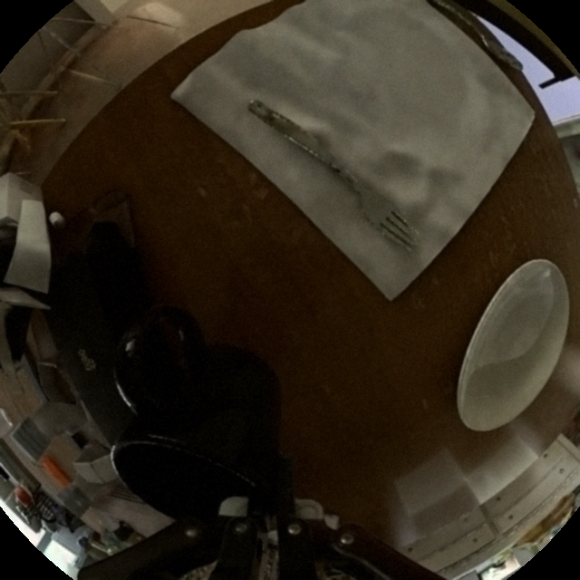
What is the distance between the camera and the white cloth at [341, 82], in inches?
6.4in
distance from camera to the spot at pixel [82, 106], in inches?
30.7in
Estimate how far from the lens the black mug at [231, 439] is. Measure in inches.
3.3in
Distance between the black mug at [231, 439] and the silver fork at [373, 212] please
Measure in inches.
7.3in
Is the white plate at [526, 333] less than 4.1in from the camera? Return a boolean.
False
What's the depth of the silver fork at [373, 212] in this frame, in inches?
7.5in
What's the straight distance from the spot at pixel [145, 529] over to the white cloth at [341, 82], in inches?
22.0in
